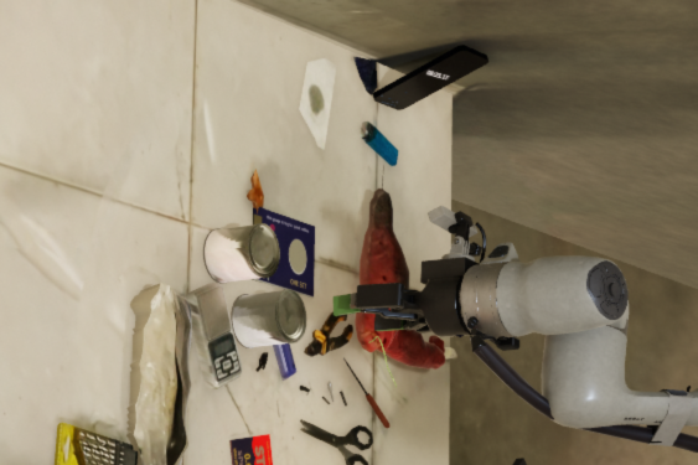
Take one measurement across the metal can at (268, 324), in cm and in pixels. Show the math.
Actual span ≈ 6.3 cm
Endpoints: (265, 292), (271, 344)
Span in pixels = √((271 − 265)² + (344 − 292)²) = 52 px
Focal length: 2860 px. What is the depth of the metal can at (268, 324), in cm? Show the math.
Depth = focal length × actual span ÷ span in pixels = 2860 × 6.3 ÷ 52 = 346.5 cm
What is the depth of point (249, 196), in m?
3.518
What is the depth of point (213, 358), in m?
3.410
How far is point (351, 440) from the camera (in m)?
3.653
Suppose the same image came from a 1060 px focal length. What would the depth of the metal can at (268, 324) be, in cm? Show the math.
Depth = focal length × actual span ÷ span in pixels = 1060 × 6.3 ÷ 52 = 128.4 cm
